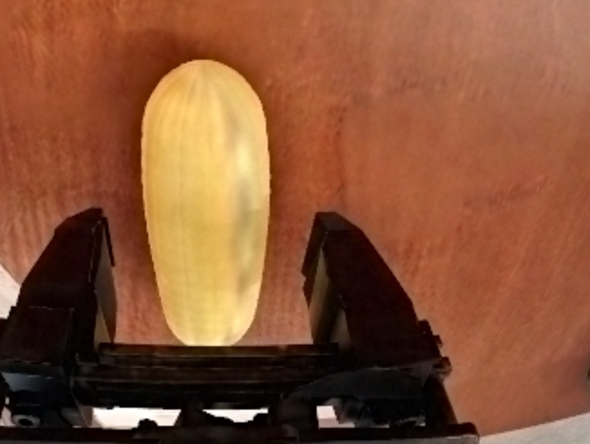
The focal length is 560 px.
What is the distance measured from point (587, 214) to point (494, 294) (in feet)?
0.148

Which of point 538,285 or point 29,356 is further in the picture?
point 538,285

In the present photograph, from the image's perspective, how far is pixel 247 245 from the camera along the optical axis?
0.131 m

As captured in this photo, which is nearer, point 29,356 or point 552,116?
point 29,356

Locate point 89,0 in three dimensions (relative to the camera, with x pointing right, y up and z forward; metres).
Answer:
(-0.048, 0.051, 0.116)

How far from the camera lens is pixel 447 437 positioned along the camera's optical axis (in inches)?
3.80

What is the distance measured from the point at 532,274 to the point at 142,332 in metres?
0.145

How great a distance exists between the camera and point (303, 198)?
16.1cm

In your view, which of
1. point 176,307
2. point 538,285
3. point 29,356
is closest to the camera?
point 29,356

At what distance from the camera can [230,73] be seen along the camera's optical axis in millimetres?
115

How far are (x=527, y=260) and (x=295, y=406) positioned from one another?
0.432 ft

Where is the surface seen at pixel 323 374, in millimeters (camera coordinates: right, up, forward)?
(6, -30, 108)

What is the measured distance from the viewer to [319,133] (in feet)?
0.484

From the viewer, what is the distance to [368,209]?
167mm

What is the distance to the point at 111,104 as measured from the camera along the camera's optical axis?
0.134 metres

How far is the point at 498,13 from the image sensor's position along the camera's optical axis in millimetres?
132

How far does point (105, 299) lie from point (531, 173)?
0.131 metres
